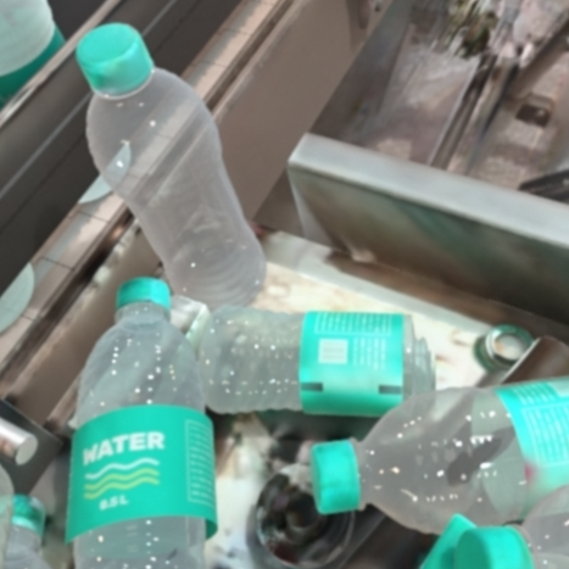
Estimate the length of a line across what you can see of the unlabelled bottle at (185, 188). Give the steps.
Physical size ≈ 5.6 cm
Edge pixels: (131, 211), (226, 171)
Size in the image = √((226 − 131)² + (211 − 171)²) = 103 px
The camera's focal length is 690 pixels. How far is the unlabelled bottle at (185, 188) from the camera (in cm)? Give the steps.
Depth = focal length × physical size / size in the image = 690 × 5.6 / 103 = 37.5 cm
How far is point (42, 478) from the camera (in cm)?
41.7
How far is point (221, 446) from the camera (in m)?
0.415
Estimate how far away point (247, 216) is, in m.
0.621
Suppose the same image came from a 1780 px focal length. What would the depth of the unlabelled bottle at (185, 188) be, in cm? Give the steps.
Depth = focal length × physical size / size in the image = 1780 × 5.6 / 103 = 96.8 cm
